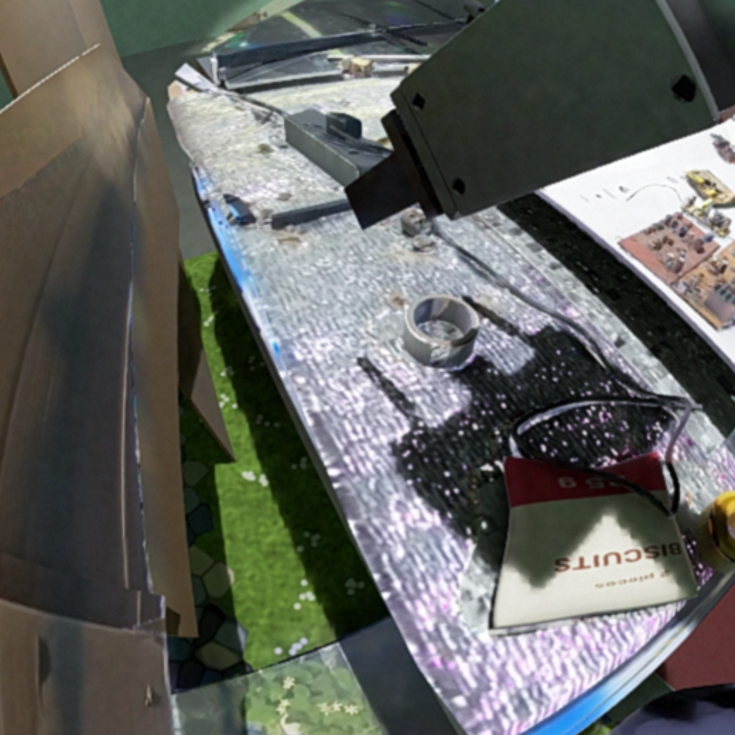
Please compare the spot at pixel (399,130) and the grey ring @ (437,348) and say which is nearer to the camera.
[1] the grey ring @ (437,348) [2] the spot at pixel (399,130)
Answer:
[2] the spot at pixel (399,130)
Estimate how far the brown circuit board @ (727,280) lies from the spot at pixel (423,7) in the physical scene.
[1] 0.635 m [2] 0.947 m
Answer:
[2] 0.947 m
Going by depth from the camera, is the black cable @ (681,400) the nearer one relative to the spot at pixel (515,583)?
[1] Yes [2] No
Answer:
[2] No
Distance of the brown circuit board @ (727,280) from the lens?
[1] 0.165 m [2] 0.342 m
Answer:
[2] 0.342 m
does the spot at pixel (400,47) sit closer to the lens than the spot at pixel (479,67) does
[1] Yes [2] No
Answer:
[2] No
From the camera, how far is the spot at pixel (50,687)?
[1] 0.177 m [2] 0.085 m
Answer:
[1] 0.177 m
